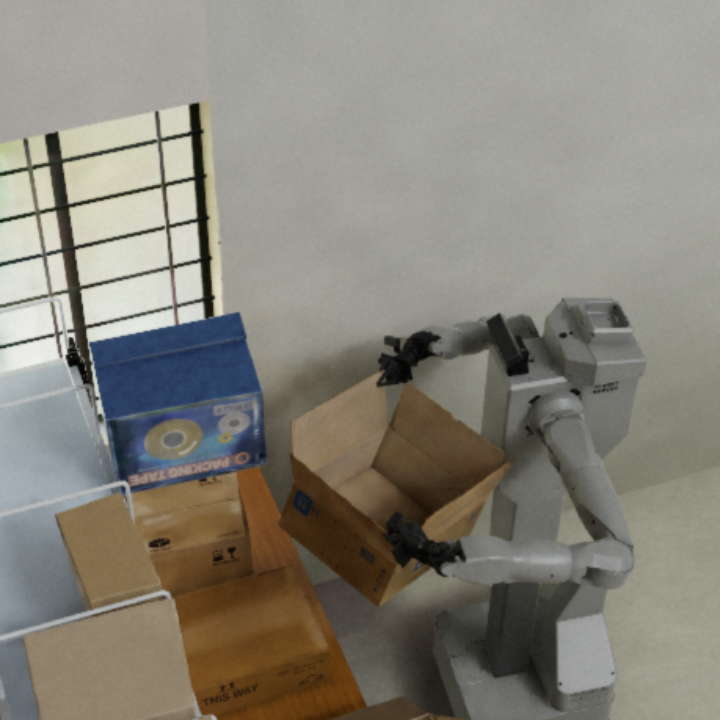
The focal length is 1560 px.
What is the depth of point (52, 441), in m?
4.245
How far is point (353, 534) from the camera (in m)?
4.174
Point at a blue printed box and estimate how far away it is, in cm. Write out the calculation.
Location: (174, 422)
Opposite edges: (103, 419), (260, 387)
Span in pixels = √((260 − 103)² + (419 − 387)²) = 160 px
Physical span ≈ 40.2 cm
Depth = focal length × physical span ÷ span in pixels = 1560 × 40.2 ÷ 160 = 392.0 cm
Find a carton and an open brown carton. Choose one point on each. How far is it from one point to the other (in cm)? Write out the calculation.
Carton: pixel (110, 565), depth ≈ 362.8 cm
Open brown carton: pixel (446, 476), depth ≈ 449.3 cm
Offset in the image plane ≈ 86.1 cm
Depth offset = 449.3 − 362.8 = 86.5 cm
Distance = √(offset in the image plane² + depth offset²) = √(86.1² + 86.5²) = 122.0 cm
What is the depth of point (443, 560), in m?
3.790
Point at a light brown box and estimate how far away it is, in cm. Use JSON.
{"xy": [209, 520], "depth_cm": 432.3}
